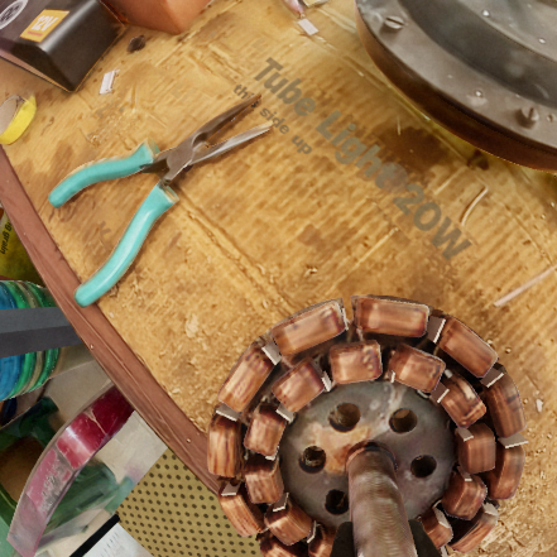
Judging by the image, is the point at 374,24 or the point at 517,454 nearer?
the point at 517,454

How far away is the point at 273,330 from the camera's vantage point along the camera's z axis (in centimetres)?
12.5

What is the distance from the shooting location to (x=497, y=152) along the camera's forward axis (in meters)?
0.15

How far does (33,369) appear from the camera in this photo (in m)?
0.72

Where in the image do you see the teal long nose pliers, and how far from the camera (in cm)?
(158, 201), 21.1 cm

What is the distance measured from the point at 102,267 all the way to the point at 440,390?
0.669 ft

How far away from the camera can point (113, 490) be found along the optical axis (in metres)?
1.07

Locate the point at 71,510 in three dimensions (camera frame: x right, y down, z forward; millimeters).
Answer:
(-719, 693, 891)

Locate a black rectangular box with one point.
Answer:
(63,51)

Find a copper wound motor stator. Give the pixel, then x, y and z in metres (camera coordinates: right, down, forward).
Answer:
(404, 368), at (0.041, 0.029, 0.112)

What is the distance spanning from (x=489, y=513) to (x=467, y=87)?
0.18 meters

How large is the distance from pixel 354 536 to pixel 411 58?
18.5 centimetres

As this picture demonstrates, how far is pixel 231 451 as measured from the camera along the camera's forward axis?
0.12 meters

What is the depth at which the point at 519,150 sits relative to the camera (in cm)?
13.7

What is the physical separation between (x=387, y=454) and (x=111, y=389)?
431 mm

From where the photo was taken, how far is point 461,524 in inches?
4.40

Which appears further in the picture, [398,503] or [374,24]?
[374,24]

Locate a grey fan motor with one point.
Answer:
[465,18]

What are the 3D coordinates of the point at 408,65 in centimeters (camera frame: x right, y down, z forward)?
(5.3, -10.1, 14.1)

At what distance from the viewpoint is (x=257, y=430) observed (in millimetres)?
120

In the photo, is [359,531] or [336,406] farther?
[336,406]
